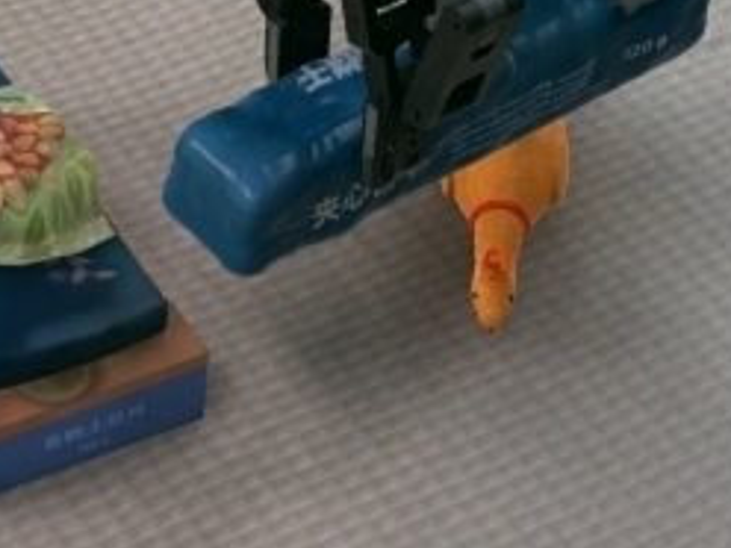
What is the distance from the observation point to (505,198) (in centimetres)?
105.3

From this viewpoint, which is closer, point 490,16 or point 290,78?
point 490,16

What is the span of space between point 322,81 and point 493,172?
0.17 meters

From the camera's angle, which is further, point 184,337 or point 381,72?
point 184,337

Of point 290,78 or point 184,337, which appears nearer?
point 290,78

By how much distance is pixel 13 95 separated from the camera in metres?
1.03

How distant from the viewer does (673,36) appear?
3.211ft

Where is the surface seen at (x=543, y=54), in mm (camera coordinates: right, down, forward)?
(62, -77, 936)

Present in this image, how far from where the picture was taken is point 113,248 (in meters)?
0.98

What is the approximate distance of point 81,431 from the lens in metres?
0.96

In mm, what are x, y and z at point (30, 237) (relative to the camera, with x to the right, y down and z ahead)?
(-123, -14, 972)

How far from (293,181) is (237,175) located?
0.02 m

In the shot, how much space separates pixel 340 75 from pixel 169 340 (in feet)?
0.42

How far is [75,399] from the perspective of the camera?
94.8 centimetres

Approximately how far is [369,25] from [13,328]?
7.46 inches

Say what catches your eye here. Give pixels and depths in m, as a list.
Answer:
- snack box [178, 360]: 0.966 m
- long blue snack package [249, 219]: 0.875 m
- dark blue case [39, 322]: 0.949 m

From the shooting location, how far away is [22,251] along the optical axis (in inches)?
38.13

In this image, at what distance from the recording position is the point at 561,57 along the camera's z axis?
942 mm
